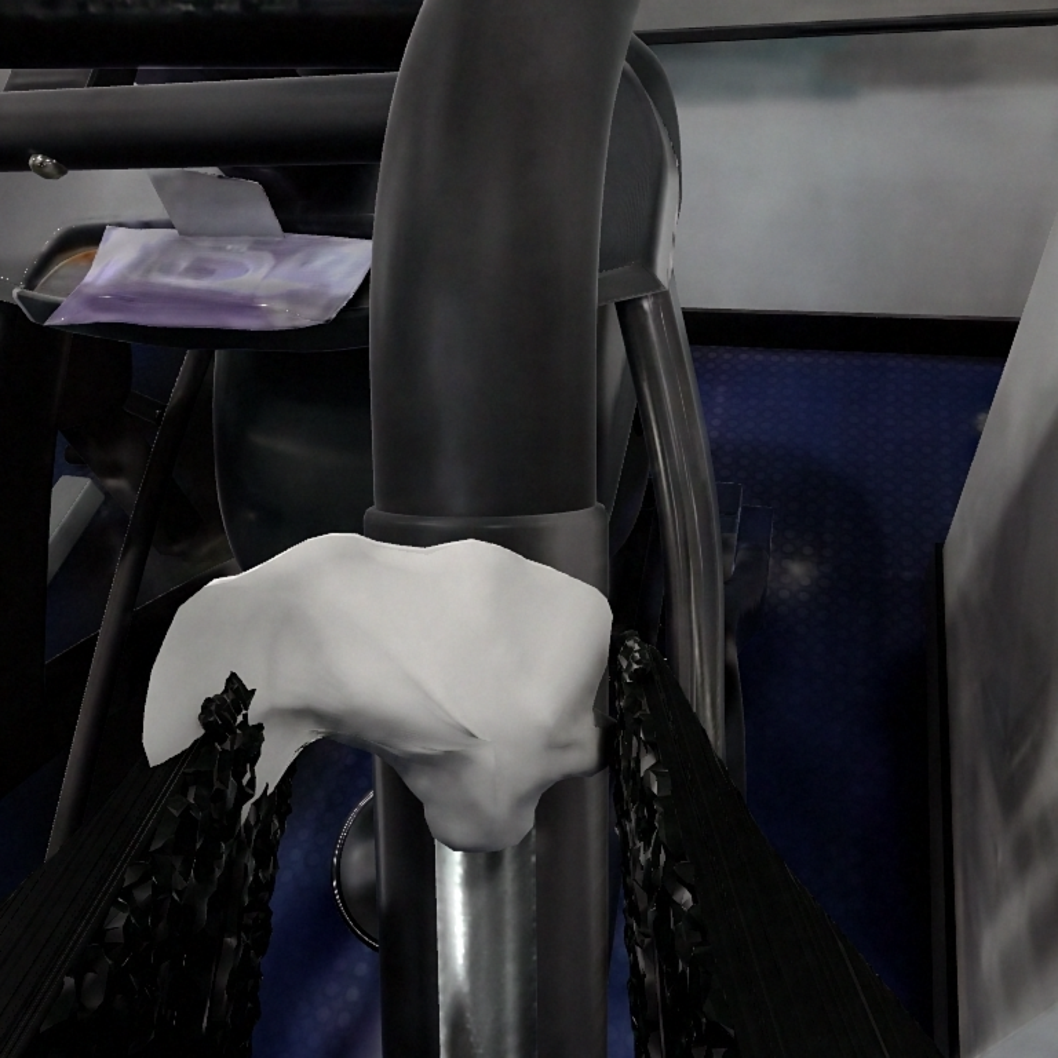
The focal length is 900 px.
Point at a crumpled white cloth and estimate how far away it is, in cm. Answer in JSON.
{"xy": [524, 675], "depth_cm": 9.6}
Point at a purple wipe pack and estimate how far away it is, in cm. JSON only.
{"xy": [177, 277], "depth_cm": 61.9}
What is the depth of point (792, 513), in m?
1.660
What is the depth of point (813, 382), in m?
1.853
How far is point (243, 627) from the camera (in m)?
0.096
